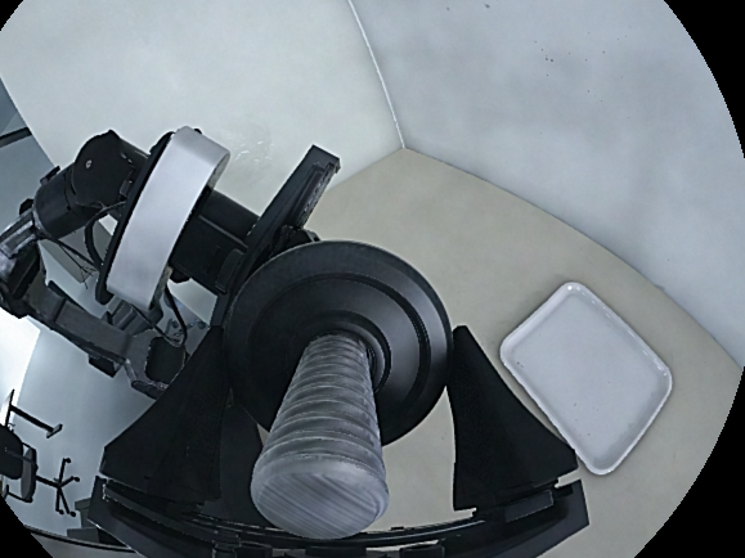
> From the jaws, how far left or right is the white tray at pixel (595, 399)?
34.4 cm to the right.
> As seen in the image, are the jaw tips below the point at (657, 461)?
No.
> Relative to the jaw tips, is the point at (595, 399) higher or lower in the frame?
The point at (595, 399) is lower in the frame.
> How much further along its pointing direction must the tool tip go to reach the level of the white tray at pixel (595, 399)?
0.5 cm or so.
